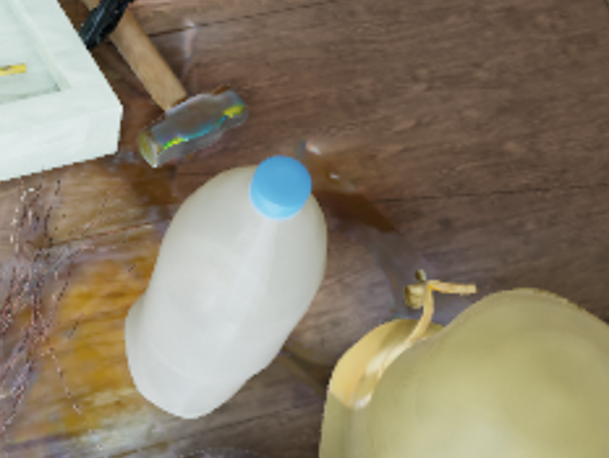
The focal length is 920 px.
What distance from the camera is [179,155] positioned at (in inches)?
33.28

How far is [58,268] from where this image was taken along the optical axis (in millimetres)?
780

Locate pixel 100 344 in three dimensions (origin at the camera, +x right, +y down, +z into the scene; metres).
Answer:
(-0.173, 0.097, 0.761)

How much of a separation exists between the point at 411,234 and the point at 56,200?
0.329m

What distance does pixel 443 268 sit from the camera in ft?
2.891

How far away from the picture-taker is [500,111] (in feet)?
3.198

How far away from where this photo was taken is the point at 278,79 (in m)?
0.923

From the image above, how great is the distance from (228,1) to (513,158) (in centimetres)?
31.8

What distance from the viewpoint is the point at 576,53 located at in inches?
40.57

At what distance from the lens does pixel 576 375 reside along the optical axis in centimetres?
69.2

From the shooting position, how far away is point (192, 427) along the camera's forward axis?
29.59 inches

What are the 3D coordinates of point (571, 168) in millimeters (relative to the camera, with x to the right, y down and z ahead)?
(252, -54, 967)
